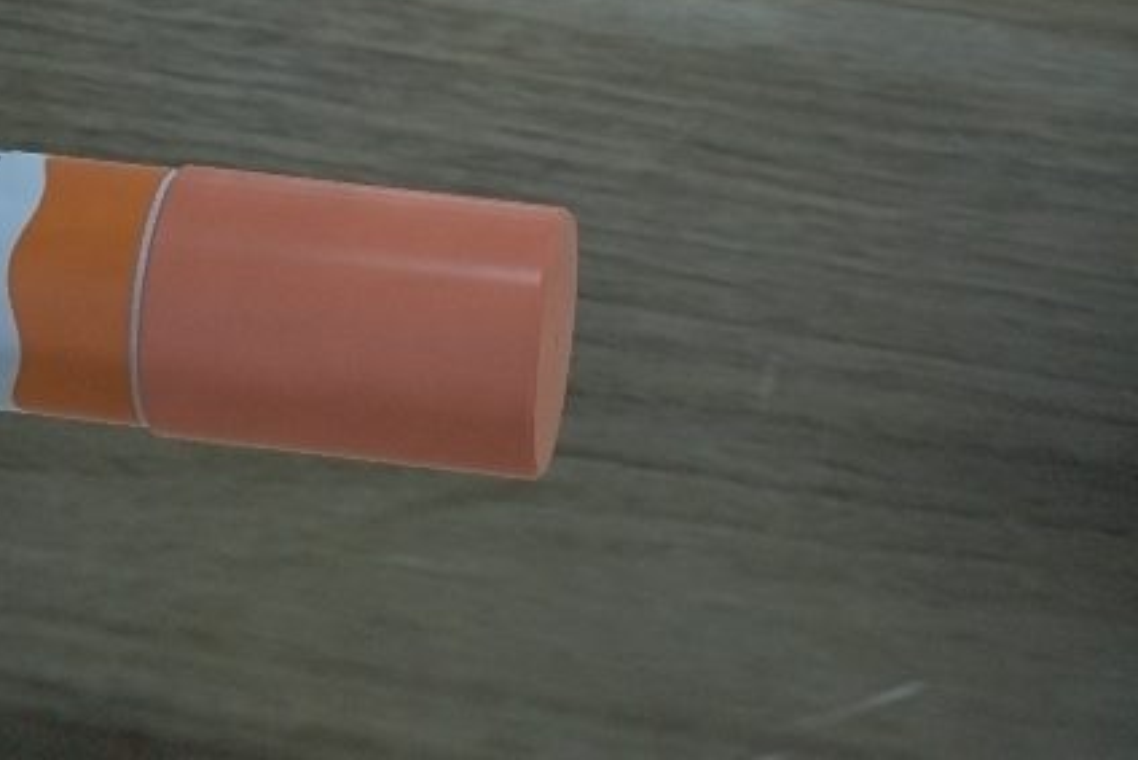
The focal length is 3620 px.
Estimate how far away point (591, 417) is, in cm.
40.9
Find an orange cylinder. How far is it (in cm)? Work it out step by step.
Position in the image: (390, 291)
Endpoints: (139, 295), (571, 346)
Apparent span = √((571 - 139)² + (346 - 295)²) = 435 px
True span ≈ 4.0 cm
Distance from the camera = focal length · true span / apparent span = 3620 · 4.0 / 435 = 33.3 cm
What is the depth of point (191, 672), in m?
0.389
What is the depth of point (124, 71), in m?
0.456
